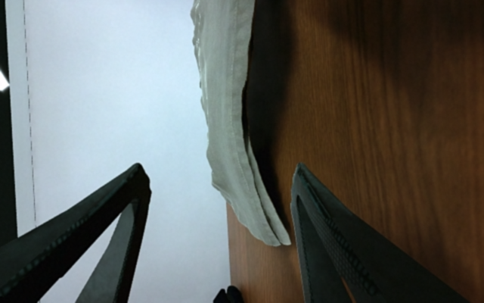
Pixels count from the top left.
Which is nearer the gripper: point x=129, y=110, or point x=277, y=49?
point x=277, y=49
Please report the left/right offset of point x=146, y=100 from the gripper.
0.195m to the left
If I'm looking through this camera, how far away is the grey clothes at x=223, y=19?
0.173m
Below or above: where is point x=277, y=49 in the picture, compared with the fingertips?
above
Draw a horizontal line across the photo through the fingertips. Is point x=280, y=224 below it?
yes
